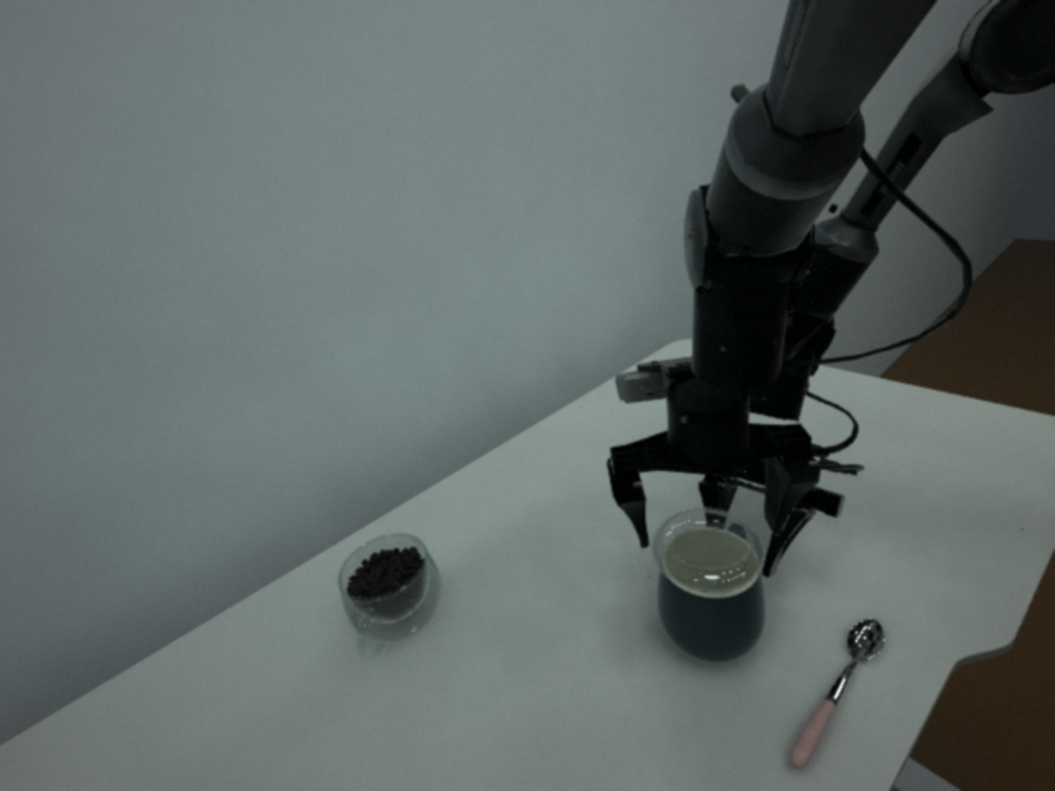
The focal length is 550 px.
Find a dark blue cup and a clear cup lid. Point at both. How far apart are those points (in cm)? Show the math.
Dark blue cup: pixel (699, 613), depth ≈ 44.7 cm
Clear cup lid: pixel (721, 565), depth ≈ 46.0 cm
Offset in the image plane ≈ 4.2 cm
Depth offset = 46.0 - 44.7 = 1.3 cm
Distance = √(offset in the image plane² + depth offset²) = √(4.2² + 1.3²) = 4.4 cm
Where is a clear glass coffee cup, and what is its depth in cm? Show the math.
Pixel: (414, 600)
Opposite edges: (373, 538), (407, 641)
Size in pixels = √((407 - 373)² + (641 - 538)²) = 108 px
Real size ≈ 11.0 cm
Depth = focal length · real size / size in pixels = 550 · 11.0 / 108 = 56.0 cm
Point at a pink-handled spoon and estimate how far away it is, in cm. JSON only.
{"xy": [871, 631], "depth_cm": 47.6}
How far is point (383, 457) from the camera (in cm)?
78.2
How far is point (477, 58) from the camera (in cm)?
71.9
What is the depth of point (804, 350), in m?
0.513
